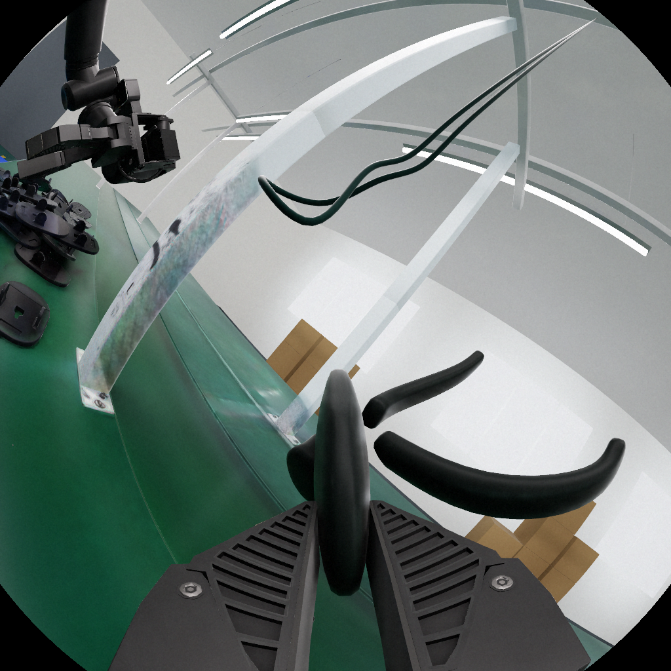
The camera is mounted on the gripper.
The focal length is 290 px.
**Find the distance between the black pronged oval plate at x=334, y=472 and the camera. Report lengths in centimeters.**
7.2 centimeters

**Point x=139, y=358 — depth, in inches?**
15.8 inches

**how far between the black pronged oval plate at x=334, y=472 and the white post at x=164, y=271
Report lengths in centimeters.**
26.5 centimeters

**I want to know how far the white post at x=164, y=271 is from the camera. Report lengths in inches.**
9.7 inches

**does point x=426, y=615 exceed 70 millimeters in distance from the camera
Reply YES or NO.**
NO

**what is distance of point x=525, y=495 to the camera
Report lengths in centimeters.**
6.5 centimeters

